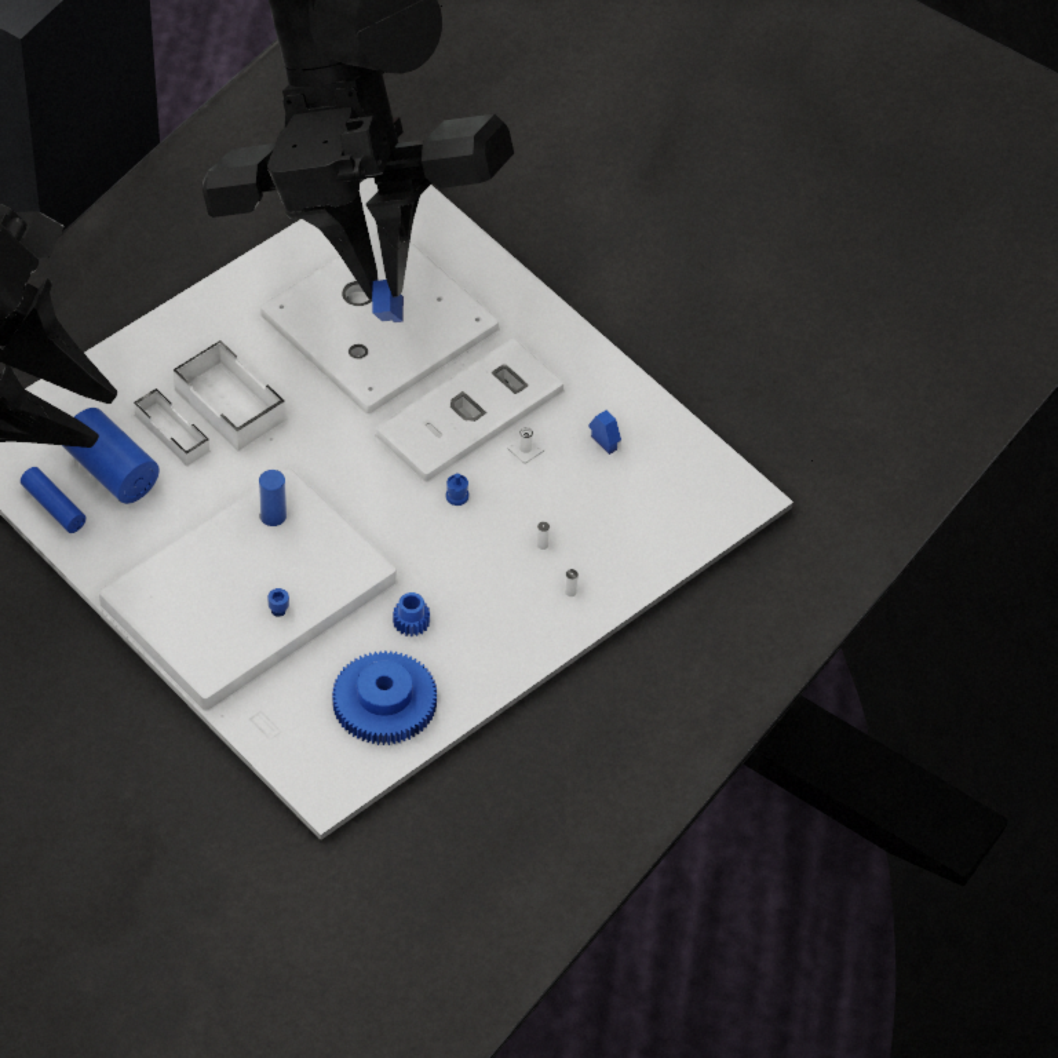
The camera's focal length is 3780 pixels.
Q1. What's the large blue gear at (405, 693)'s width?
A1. Best guess: 0.06 m.

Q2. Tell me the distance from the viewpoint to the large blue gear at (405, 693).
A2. I'd say 2.26 m.

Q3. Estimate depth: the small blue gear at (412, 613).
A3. Close to 2.29 m.

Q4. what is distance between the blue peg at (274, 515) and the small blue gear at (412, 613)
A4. 0.11 m or so.

